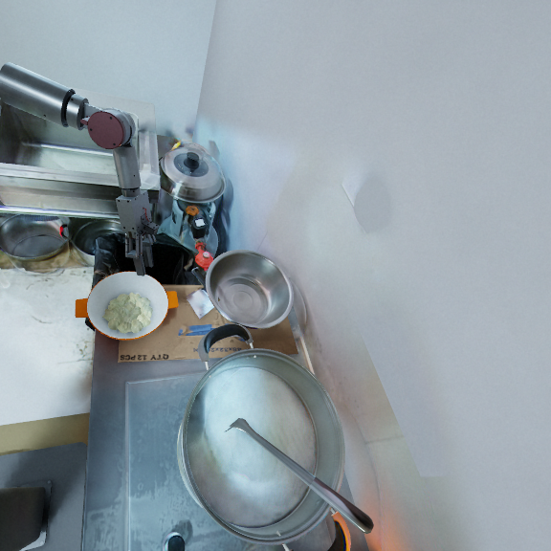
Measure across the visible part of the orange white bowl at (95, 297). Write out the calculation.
True size ≈ 19.6 cm
Edges: (95, 285), (159, 325)
Size in pixels = √((159 − 95)² + (325 − 285)²) = 75 px
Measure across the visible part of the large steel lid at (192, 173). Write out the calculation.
True size ≈ 23.2 cm
Edges: (192, 148), (192, 202)
Size in pixels = 202 − 148 = 54 px
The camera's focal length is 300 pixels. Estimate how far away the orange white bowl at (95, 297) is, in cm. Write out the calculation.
Distance from the camera = focal length × true size ÷ size in pixels = 300 × 19.6 ÷ 75 = 78.4 cm
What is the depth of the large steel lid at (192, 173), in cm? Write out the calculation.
Distance from the camera = focal length × true size ÷ size in pixels = 300 × 23.2 ÷ 54 = 128.9 cm
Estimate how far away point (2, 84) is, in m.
0.535
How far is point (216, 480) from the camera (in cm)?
52.7
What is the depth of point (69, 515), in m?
1.116
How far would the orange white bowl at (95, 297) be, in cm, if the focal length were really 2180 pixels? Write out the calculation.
Distance from the camera = focal length × true size ÷ size in pixels = 2180 × 19.6 ÷ 75 = 569.7 cm
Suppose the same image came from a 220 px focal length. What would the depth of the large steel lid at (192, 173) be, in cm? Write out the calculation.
Distance from the camera = focal length × true size ÷ size in pixels = 220 × 23.2 ÷ 54 = 94.5 cm
